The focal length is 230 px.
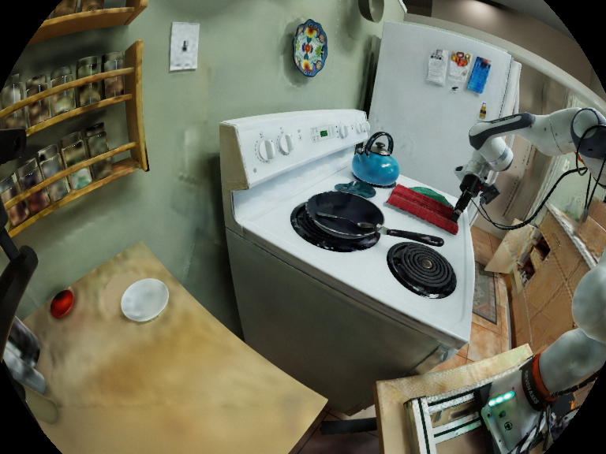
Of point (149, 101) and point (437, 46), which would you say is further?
point (437, 46)

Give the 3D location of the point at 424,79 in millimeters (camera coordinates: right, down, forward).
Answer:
(610, -740, 860)

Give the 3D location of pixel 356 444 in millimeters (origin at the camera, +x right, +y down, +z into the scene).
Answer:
(258, 1053, 726)

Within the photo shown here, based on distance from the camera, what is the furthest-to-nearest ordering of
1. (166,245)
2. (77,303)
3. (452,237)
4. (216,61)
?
(452,237), (166,245), (216,61), (77,303)

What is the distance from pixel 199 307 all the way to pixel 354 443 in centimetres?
107.6

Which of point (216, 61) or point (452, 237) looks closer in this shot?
point (216, 61)

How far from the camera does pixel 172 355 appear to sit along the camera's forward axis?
0.269 metres

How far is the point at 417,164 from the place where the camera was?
43.24 inches

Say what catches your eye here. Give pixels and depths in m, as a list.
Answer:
- white disc (144, 294): 0.341 m
- black frying pan (353, 206): 0.648 m
- stove knob (269, 153): 0.478 m
- blue kettle (385, 168): 0.775 m
- red cloth (440, 211): 0.699 m

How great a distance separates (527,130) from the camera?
34.2 centimetres

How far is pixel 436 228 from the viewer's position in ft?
2.090

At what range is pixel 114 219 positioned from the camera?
38.1 cm

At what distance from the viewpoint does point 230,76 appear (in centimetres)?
47.7

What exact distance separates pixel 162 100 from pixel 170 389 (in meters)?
0.529

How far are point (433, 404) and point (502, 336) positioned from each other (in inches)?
65.37

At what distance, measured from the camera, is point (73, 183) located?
0.759 ft

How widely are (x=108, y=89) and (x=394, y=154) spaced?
1251mm

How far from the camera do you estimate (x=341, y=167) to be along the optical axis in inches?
37.45
